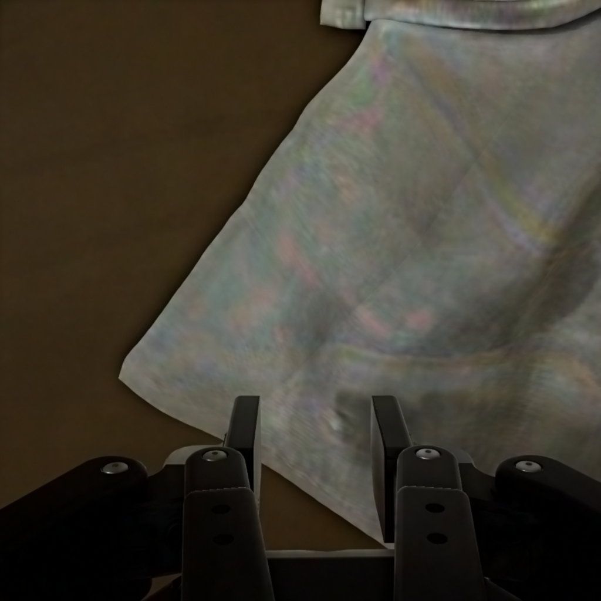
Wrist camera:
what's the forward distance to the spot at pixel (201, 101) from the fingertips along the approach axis 4.3cm
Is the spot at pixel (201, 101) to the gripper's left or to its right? Left
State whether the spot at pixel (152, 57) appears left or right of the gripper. Left
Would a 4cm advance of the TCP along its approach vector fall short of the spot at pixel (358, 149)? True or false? False
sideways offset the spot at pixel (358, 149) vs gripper 1.1cm to the right
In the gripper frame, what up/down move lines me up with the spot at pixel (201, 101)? 8.8cm up
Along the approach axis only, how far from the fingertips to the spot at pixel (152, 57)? 4.4cm
